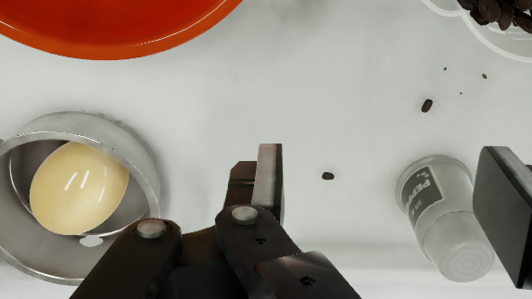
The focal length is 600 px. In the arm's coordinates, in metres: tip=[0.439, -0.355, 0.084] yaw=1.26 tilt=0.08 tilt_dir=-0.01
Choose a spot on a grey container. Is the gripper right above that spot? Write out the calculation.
Grey container: at (430, 189)
Spot straight below the gripper: (327, 17)
Offset right in the picture ≈ 0.058 m
Offset up in the picture ≈ -0.086 m
Picture right, in the arm's axes = (cos(yaw), sin(yaw)) = (cos(1.26), sin(1.26)) = (0.306, 0.952)
Picture up, in the arm's axes = (-sin(yaw), cos(yaw)) = (-0.952, 0.306)
Move = offset right × picture right + offset up × picture up = 0.058 × (0.306, 0.952) + (-0.086) × (-0.952, 0.306) = (0.100, 0.029) m
Target = tip + move = (0.439, -0.355) + (0.100, 0.029) = (0.539, -0.326) m
Distance to move = √(0.100² + 0.029²) = 0.104 m
Lined up (within 0.02 m)? 0.104 ≥ 0.02, so no
